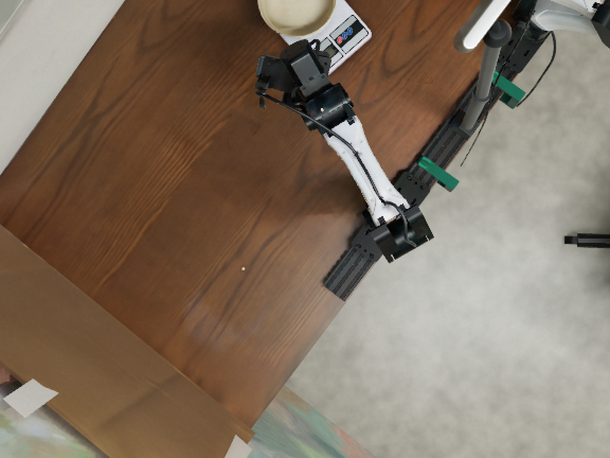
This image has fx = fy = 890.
Question: Estimate how far from the lens the spot at pixel x=108, y=234 is.
Answer: 2.01 metres.

Question: In terms of depth, which comes first from the camera: the spot at pixel x=364, y=46 or the spot at pixel x=464, y=364?
Answer: The spot at pixel x=364, y=46.

Question: The spot at pixel x=362, y=161 is it farther from camera than the spot at pixel x=179, y=365?
Answer: Nope.

Question: Is the spot at pixel x=234, y=280 more distant from the camera than 1 metre?
Answer: Yep.

Question: Depth to the spot at pixel x=113, y=225, please.
Answer: 2.01 metres.

